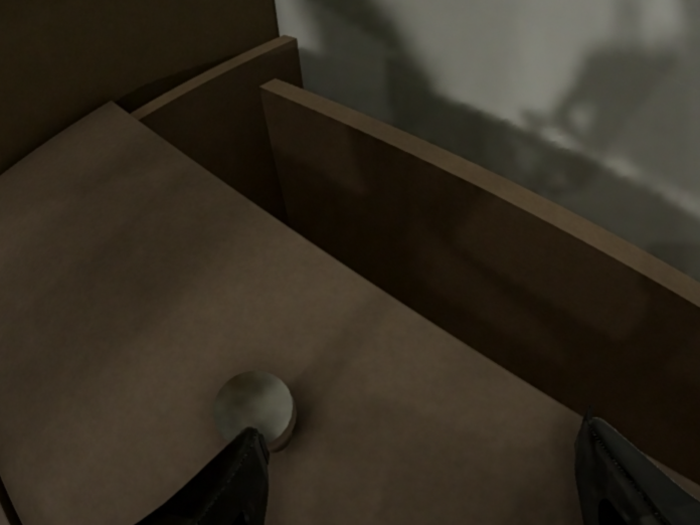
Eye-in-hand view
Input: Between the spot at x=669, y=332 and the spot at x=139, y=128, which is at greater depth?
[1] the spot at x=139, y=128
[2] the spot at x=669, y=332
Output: 1
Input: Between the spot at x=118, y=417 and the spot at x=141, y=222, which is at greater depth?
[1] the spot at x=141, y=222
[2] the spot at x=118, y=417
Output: 1
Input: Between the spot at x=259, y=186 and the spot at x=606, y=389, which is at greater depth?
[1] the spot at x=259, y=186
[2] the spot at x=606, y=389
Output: 1
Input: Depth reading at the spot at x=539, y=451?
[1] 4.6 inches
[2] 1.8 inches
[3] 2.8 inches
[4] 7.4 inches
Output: 1
